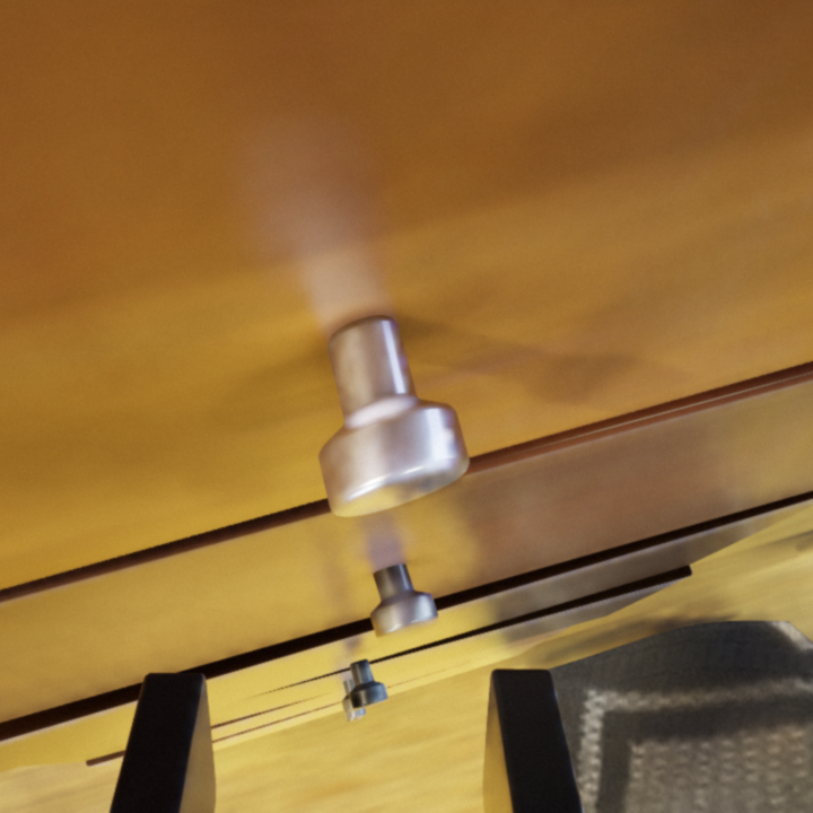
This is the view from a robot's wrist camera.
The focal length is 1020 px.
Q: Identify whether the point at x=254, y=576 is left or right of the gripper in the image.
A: Left
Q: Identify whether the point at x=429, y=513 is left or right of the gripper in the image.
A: Right
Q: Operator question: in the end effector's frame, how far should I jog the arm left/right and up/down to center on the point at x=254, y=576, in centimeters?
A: Left 1.8 cm, down 2.2 cm
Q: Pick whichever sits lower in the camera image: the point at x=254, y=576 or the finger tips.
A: The finger tips
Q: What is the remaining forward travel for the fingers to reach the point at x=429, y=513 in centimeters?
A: 6.1 cm
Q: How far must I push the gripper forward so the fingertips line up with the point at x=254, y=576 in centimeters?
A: 6.5 cm
